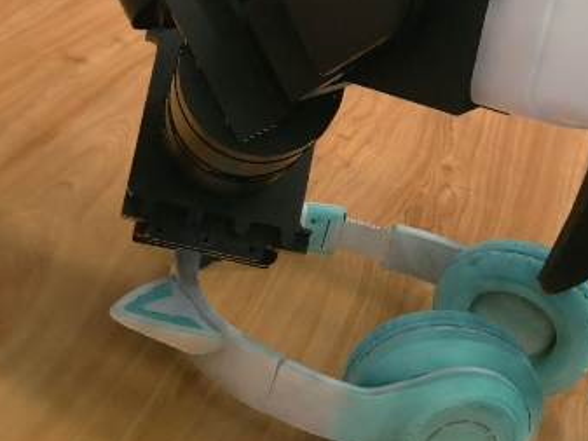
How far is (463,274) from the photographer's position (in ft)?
2.077

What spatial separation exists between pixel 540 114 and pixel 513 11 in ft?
0.100

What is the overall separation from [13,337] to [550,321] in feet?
0.906

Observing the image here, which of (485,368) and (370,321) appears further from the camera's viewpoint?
(370,321)

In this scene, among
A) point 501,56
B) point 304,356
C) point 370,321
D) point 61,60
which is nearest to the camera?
point 501,56

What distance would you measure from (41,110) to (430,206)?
0.271 meters

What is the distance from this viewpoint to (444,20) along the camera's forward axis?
34.8 cm

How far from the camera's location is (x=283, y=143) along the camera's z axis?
0.402 meters

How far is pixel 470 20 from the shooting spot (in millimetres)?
344

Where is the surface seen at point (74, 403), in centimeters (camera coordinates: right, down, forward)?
(-9.4, 7.8, 50.9)

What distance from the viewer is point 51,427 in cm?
49.2

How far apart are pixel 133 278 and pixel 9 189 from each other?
0.269 ft

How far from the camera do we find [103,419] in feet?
1.671

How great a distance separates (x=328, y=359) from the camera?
2.026 ft

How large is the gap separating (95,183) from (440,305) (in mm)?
198

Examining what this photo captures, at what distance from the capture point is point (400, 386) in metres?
0.522

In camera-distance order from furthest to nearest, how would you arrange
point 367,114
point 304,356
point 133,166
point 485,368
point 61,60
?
1. point 367,114
2. point 61,60
3. point 304,356
4. point 485,368
5. point 133,166

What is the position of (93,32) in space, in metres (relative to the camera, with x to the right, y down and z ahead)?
(-0.136, -0.128, 0.807)

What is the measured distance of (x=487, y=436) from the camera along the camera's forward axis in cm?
52.8

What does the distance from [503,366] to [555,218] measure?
369 millimetres

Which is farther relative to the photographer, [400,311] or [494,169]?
[494,169]

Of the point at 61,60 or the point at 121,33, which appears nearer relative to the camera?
the point at 61,60

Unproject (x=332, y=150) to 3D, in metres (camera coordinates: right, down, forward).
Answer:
(0.026, -0.047, 0.817)
